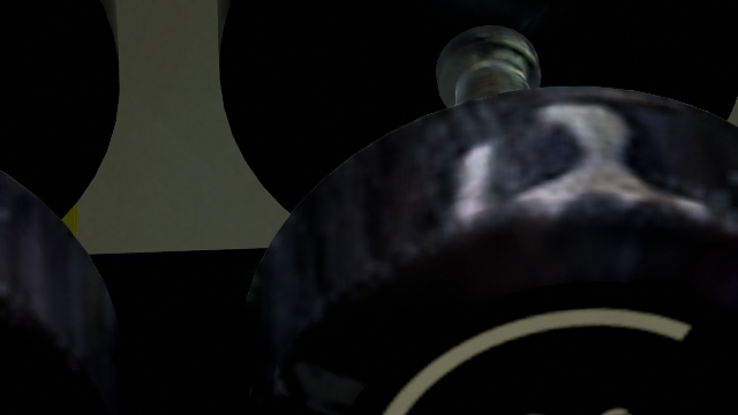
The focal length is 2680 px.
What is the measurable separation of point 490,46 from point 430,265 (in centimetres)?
21.8

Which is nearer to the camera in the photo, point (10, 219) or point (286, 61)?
point (10, 219)

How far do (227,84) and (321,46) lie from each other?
0.122 ft

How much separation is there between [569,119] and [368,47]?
0.196 m

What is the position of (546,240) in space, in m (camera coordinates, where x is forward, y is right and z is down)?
(0.747, 0.049, 0.009)

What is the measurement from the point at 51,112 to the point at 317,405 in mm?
241

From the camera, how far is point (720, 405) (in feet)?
2.575

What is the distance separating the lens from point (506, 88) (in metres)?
0.934

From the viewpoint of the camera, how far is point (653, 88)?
982 mm

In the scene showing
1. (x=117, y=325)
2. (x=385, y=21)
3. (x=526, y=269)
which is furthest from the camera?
(x=385, y=21)

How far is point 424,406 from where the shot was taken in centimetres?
77.6

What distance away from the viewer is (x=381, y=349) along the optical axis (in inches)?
30.01

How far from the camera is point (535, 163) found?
2.496 ft

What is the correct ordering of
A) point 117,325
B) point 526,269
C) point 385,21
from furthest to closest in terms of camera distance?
point 385,21 > point 117,325 > point 526,269

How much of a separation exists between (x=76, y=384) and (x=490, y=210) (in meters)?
0.131

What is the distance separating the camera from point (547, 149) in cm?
76.5

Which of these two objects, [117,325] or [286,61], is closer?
[117,325]

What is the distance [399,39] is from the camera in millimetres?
959

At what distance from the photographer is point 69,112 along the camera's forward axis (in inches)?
38.34

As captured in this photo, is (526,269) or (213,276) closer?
(526,269)

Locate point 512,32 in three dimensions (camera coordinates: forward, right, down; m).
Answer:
(0.958, 0.051, -0.063)

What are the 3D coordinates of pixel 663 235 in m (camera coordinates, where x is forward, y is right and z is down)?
(0.750, 0.083, 0.008)

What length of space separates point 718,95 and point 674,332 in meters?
0.237
